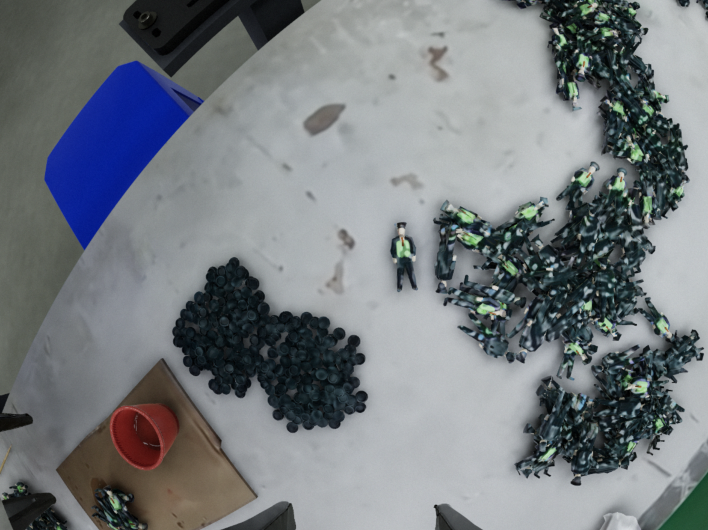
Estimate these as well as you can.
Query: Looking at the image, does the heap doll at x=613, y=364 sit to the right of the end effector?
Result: Yes
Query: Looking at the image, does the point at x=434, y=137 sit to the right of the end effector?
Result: Yes
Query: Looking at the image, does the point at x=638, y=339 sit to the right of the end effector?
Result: Yes
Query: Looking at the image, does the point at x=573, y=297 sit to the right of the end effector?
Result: Yes
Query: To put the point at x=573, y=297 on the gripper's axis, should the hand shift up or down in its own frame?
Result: Up
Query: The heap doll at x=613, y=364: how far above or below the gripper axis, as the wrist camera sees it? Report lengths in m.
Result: Up 0.04 metres
